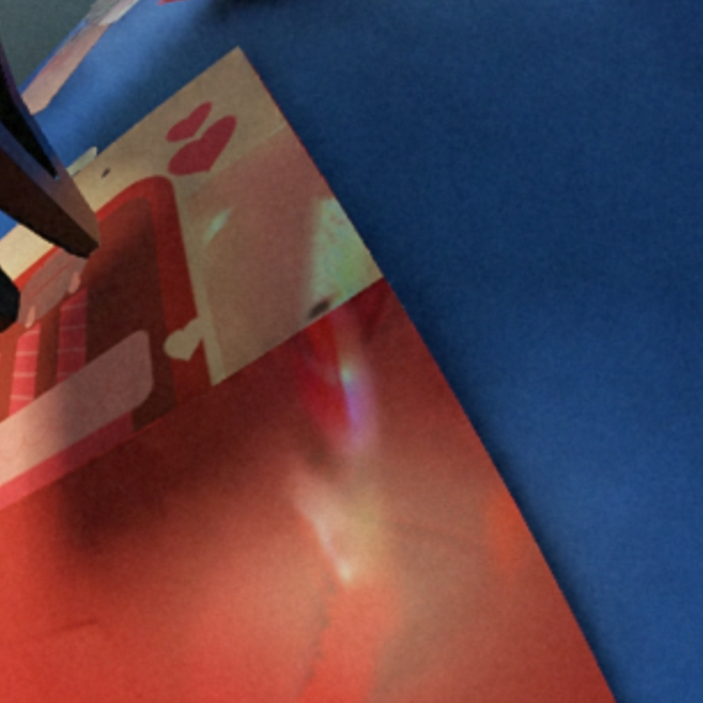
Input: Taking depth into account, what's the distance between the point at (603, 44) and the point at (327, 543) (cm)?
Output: 10.4
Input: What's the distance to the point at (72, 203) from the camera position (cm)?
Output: 9.5
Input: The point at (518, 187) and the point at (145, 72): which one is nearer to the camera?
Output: point at (518, 187)
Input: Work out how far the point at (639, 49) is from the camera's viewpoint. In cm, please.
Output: 9.1
